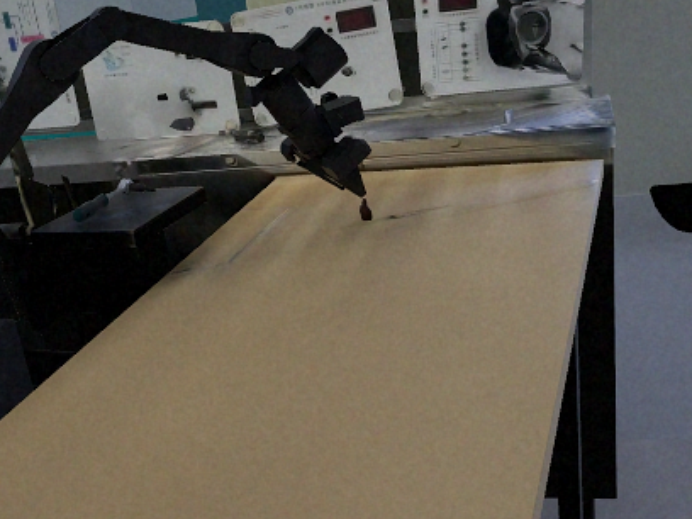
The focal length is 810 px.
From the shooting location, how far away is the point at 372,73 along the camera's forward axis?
5.482 feet

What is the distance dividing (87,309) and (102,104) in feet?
2.683

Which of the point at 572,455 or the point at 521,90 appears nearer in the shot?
the point at 572,455

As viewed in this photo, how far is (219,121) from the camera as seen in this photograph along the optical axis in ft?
5.813

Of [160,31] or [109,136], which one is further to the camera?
[109,136]

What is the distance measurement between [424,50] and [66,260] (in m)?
0.862

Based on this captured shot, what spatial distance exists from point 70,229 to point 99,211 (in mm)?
83

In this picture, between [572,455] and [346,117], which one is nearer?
[346,117]

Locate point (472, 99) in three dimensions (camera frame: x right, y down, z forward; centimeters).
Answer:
(26.9, -34.1, 170.8)

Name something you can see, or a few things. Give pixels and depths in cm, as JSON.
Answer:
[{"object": "ratchet wrench", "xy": [78, 212], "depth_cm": 110.9}]

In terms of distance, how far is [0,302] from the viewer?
137.4 cm

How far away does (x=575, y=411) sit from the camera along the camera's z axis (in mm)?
1416

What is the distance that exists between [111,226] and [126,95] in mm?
791

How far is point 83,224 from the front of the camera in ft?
3.658

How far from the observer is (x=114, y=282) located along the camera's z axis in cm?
110.6

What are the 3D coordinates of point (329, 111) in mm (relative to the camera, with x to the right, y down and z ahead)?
(-22, -207, 1129)

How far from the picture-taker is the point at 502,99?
1695 mm

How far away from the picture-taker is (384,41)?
1642 mm
